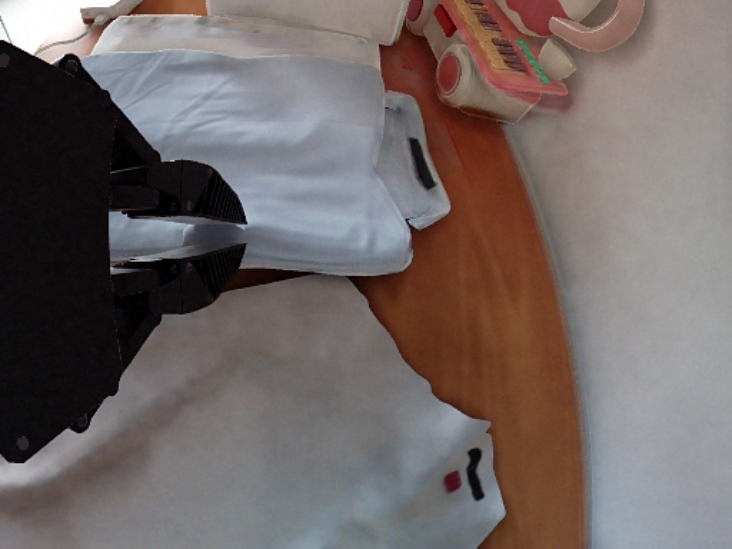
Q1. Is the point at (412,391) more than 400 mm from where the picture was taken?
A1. no

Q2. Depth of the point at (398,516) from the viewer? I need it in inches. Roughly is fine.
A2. 8 in

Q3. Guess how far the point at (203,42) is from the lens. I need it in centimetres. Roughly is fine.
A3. 26 cm

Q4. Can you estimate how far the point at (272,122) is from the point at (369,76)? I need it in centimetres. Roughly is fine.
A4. 11 cm

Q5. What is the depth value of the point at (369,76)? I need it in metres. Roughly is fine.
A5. 0.28 m

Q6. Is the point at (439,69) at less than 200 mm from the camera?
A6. no

